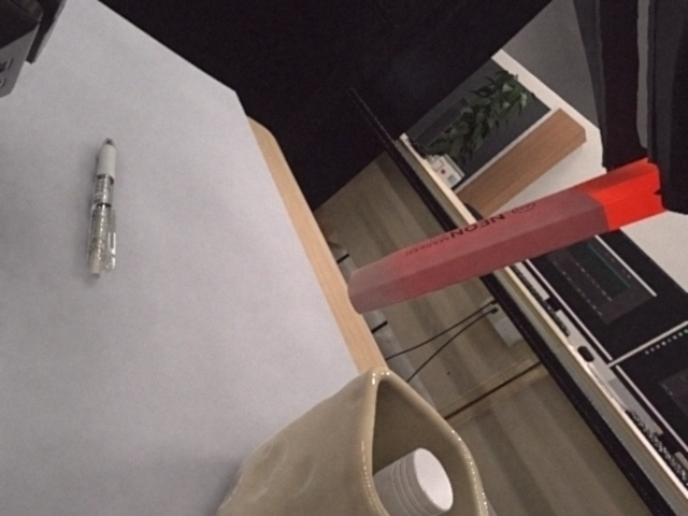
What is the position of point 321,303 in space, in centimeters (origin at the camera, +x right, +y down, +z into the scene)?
(-2.3, 4.9, 41.7)

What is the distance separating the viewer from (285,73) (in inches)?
68.86

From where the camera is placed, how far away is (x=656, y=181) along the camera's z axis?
0.350 feet

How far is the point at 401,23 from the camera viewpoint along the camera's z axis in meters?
1.428

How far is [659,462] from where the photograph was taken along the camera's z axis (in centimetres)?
98.6

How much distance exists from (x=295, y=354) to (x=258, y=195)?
0.222 metres

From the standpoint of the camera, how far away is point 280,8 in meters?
1.498

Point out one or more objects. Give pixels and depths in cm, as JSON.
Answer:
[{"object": "clear pen", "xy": [104, 253], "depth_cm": 23.9}]

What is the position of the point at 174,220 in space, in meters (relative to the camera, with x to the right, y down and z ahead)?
(-0.140, -0.031, 0.325)

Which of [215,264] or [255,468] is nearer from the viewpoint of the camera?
[255,468]

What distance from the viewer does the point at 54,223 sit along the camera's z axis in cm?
23.9

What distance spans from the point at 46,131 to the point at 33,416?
212 mm

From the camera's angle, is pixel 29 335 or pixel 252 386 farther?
pixel 252 386

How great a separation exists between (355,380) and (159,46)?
574 mm

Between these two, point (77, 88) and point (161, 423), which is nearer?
point (161, 423)

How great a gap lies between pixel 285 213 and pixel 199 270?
20.3 centimetres

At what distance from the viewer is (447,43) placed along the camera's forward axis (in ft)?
4.528

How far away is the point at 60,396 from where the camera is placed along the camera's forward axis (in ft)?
0.596
